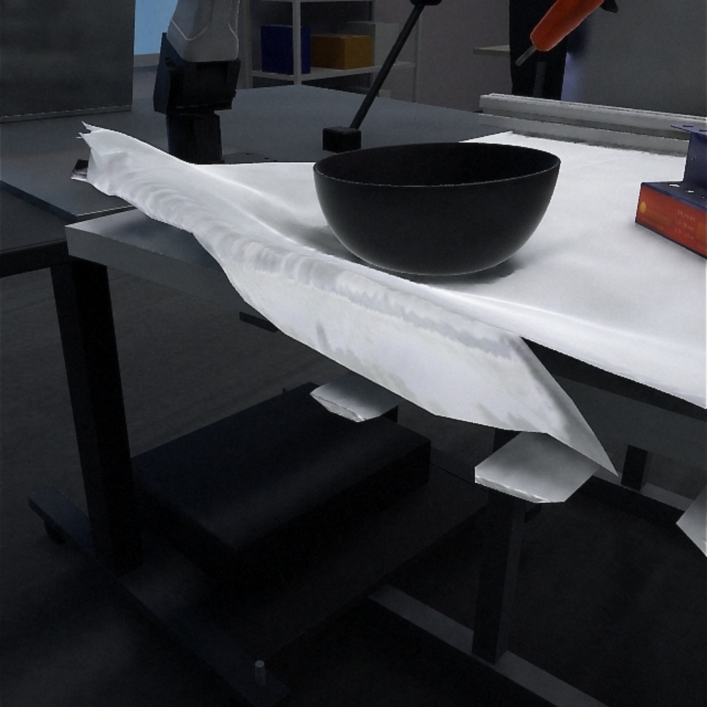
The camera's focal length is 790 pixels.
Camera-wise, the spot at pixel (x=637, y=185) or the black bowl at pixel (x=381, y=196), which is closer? the black bowl at pixel (x=381, y=196)
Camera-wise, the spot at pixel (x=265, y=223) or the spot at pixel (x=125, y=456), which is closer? the spot at pixel (x=265, y=223)
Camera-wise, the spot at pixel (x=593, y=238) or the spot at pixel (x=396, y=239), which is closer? the spot at pixel (x=396, y=239)
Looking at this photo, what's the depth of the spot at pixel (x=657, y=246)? 60.9 cm
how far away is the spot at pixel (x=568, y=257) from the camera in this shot 57.4 cm
